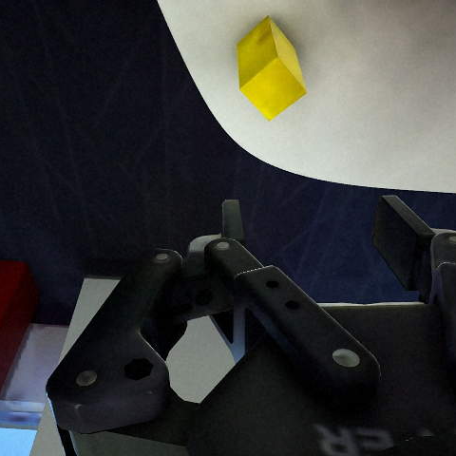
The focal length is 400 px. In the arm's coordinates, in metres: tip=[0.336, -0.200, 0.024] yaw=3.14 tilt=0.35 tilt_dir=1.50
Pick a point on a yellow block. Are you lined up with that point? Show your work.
Yellow block: at (265, 86)
Spot straight below the gripper: (282, 99)
Error right in the picture ≈ -0.010 m
Error up in the picture ≈ 0.008 m
Picture right, in the arm's axes = (cos(yaw), sin(yaw)) = (cos(3.14), sin(3.14)) = (-1.000, 0.002)
Picture up, in the arm's axes = (-sin(yaw), cos(yaw)) = (-0.002, -1.000)
Move = error right * picture right + error up * picture up = -0.010 * (-1.000, 0.002) + 0.008 * (-0.002, -1.000) = (0.010, -0.008) m
Goal = tip + move = (0.336, -0.200) + (0.010, -0.008) = (0.346, -0.208) m
Length of the move = sqrt(0.010^2 + (-0.008)^2) = 0.013 m
Lined up (within 0.02 m)? 0.013 < 0.02, so yes
